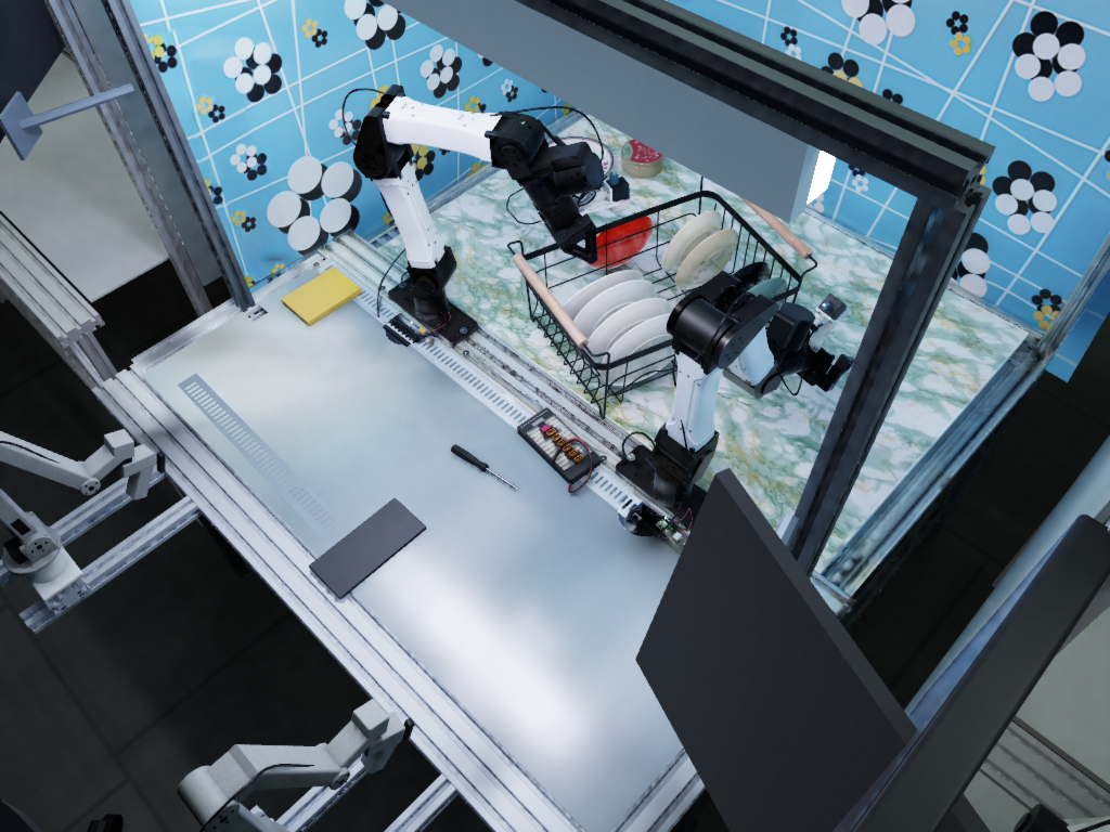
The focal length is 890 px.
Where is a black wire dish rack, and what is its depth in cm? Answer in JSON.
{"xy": [776, 224], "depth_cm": 158.4}
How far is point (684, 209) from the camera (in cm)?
191.9
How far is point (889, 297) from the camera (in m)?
0.568
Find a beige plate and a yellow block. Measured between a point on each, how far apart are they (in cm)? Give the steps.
Beige plate: at (702, 270), depth: about 168.6 cm
Yellow block: at (319, 306), depth: about 174.1 cm
Offset across the image: about 74.7 cm
Depth offset = 174.1 - 168.6 = 5.5 cm
Distance = sqrt(offset across the image^2 + depth offset^2) = sqrt(74.7^2 + 5.5^2) = 74.9 cm
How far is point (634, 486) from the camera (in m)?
1.484
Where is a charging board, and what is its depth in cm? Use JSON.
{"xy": [576, 456], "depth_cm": 150.6}
